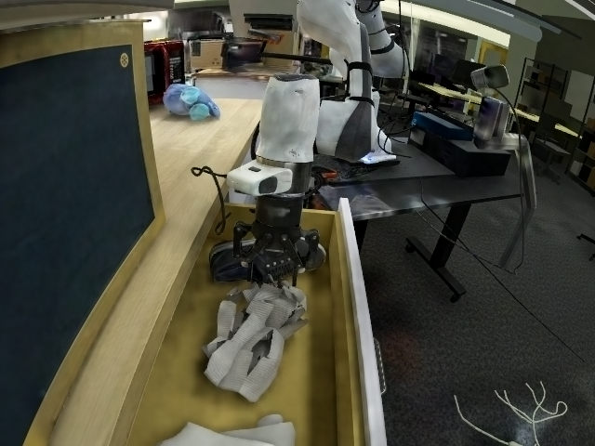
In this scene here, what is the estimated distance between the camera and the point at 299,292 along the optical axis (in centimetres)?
52.0

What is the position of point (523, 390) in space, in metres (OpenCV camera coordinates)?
(1.080, 0.800, 1.035)

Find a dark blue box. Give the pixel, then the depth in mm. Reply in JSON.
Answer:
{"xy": [454, 127], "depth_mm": 1094}

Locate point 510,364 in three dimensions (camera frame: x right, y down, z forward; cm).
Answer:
(106.5, 70.8, 116.7)

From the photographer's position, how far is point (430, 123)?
1.16 metres

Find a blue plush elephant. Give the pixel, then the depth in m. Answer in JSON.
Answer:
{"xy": [176, 98], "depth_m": 0.983}

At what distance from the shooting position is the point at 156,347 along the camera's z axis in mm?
324

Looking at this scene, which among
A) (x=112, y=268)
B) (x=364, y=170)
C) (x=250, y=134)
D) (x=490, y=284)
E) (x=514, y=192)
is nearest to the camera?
(x=112, y=268)

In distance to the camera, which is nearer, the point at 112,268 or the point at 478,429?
the point at 112,268

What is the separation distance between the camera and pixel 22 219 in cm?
18.3

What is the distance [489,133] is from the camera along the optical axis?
1.292 feet

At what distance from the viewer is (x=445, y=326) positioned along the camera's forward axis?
4.549ft

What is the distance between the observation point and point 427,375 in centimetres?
115.6

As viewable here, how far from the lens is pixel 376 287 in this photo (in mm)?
1604

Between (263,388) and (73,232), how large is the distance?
33.2 cm

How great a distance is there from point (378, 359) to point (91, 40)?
564mm

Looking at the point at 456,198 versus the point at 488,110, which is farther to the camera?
the point at 456,198

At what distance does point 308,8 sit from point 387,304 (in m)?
1.39

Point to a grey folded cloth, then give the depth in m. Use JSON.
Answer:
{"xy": [257, 334], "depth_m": 0.456}

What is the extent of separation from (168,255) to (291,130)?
0.25 m
